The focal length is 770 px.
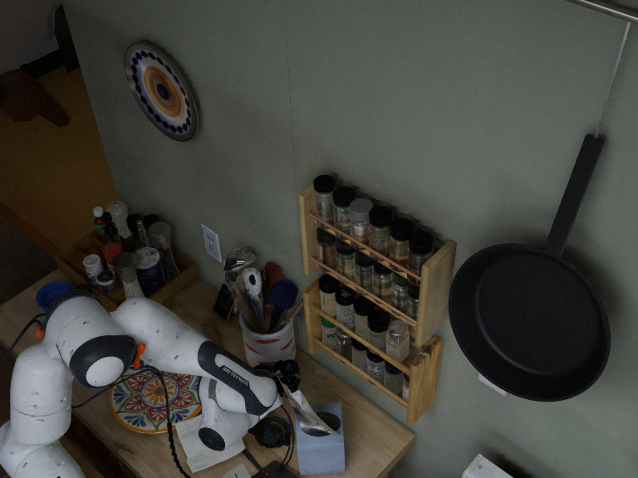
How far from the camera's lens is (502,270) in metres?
1.279

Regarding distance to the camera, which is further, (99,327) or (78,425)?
(78,425)

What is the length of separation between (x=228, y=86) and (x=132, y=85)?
0.364 metres

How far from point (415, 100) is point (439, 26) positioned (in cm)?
15.5

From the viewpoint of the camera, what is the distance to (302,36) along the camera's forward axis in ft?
4.659

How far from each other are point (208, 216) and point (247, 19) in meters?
0.718

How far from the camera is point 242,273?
1961 millimetres

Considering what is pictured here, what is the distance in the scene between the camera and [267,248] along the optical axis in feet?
6.463

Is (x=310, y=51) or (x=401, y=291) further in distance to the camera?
(x=401, y=291)

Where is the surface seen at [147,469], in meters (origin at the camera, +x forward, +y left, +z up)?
(1.901, 0.424, -0.569)

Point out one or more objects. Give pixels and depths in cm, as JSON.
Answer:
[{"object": "wooden spice shelf", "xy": [430, 274], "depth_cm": 140.8}, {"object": "blue tissue box", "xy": [326, 447], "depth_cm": 179.8}, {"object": "hanging pan", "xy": [520, 299], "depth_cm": 127.5}]

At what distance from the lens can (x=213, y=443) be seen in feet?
5.541

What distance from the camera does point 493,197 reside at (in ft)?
4.284

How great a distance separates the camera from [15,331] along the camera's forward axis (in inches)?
87.60

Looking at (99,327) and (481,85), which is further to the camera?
(99,327)

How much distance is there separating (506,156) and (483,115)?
0.076 m

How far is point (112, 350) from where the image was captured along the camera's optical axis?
1.363 metres

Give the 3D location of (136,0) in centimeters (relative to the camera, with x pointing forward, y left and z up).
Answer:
(174.9, 41.4, 54.3)
